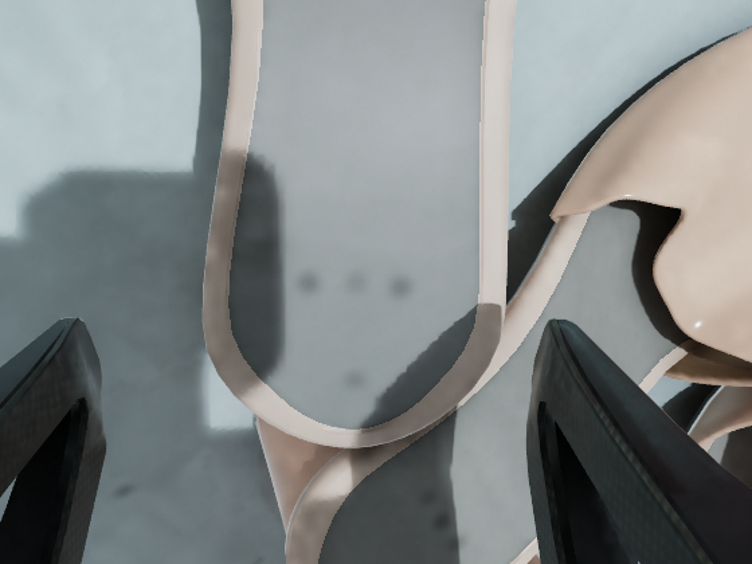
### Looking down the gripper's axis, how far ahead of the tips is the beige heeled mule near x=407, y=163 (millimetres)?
Around 30 mm forward.

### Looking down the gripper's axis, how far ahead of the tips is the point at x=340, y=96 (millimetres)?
Around 36 mm forward.

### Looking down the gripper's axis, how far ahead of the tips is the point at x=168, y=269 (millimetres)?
Around 62 mm forward.

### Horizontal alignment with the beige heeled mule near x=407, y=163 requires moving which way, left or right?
Right, I think.

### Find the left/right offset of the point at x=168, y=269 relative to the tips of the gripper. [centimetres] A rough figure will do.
Maybe 4 cm left.

